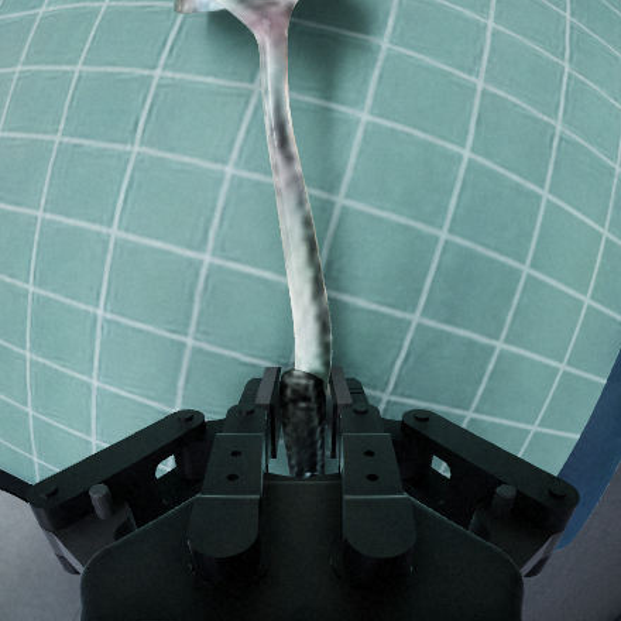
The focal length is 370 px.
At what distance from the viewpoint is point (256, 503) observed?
0.06 m

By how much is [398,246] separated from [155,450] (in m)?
0.12

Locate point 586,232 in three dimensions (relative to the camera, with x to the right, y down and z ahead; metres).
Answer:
(0.143, -0.041, 0.151)

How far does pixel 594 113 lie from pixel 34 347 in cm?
32.9

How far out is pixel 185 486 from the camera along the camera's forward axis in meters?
0.10

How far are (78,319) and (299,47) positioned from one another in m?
0.17

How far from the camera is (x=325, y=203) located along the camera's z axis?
14.8cm

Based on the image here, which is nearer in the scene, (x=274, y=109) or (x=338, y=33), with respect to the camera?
(x=274, y=109)

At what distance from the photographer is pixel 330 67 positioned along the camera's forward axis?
134mm

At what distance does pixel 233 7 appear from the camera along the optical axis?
81 mm

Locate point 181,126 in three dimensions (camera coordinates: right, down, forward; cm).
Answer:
(-5.5, -8.0, 13.8)

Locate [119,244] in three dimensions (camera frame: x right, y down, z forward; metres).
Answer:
(-0.086, -0.030, 0.149)

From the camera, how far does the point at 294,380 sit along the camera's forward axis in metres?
0.13

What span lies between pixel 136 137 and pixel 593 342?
0.26 metres

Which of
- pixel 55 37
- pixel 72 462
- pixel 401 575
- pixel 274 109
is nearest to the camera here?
pixel 401 575

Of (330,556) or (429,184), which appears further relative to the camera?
(429,184)

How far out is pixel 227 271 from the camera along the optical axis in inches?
6.04

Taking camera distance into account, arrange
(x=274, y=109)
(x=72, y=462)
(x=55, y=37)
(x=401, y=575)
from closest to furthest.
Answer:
(x=401, y=575) → (x=274, y=109) → (x=55, y=37) → (x=72, y=462)

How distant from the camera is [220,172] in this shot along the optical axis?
14.4 centimetres

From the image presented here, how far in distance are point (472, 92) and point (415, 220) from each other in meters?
0.07

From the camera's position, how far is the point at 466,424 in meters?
0.17

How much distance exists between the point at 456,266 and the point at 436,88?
0.08m

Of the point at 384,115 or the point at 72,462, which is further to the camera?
the point at 72,462
